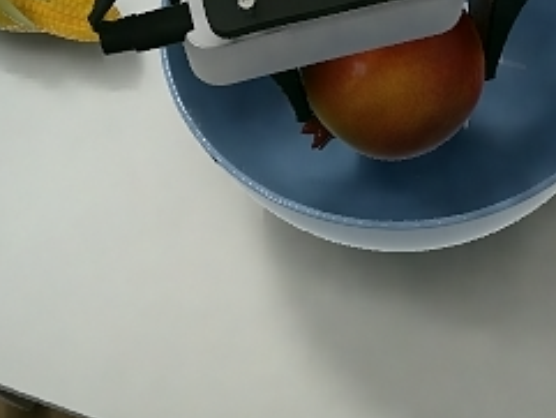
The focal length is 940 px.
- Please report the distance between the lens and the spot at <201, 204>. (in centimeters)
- 46.8 centimetres.
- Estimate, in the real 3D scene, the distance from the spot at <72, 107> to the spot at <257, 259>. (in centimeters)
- 13.3 centimetres.
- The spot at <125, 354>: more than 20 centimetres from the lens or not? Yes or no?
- Yes.
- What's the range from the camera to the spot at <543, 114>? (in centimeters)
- 43.7 centimetres.
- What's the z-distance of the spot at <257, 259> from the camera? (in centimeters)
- 45.2 centimetres.
